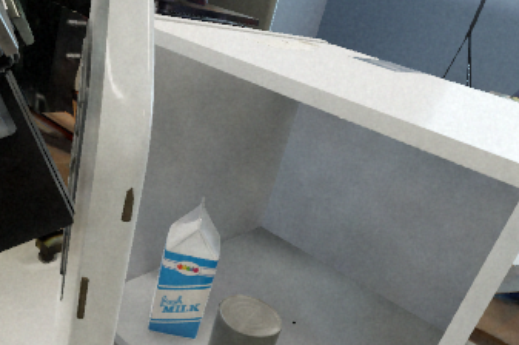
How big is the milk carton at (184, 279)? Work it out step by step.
Physical size ≈ 10.9 cm
Edges: (171, 335), (204, 200)
Size in pixels = √((204 − 171)² + (335 − 200)²) = 139 px
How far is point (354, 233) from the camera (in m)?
0.516
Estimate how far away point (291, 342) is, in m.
0.406
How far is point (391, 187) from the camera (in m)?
0.482
